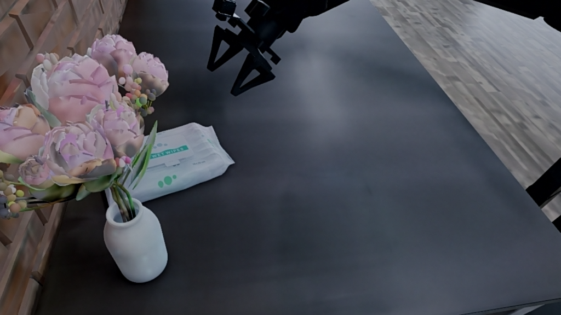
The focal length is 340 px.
camera range to the spot at (x=560, y=289): 517 mm
camera range to the white vase at (x=144, y=243): 394 mm
camera range to the spot at (x=47, y=255): 488 mm
camera range to the spot at (x=391, y=175): 642 mm
camera range to the spot at (x=446, y=199): 616 mm
camera range to the spot at (x=80, y=120): 281 mm
measured depth of the spot at (x=5, y=94): 421 mm
